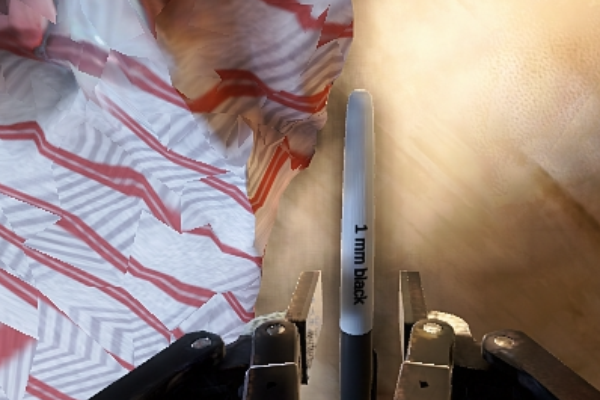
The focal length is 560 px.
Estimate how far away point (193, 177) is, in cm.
16.9
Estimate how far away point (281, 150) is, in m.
0.182
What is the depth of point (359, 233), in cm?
19.2
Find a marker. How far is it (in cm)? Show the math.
Pixel: (358, 201)
Endpoints: (357, 89), (357, 335)
Span in the image = 335 - 89 = 246 px
Physical span ≈ 8.8 cm
Depth = focal length × physical span / span in the image = 560 × 8.8 / 246 = 20.0 cm
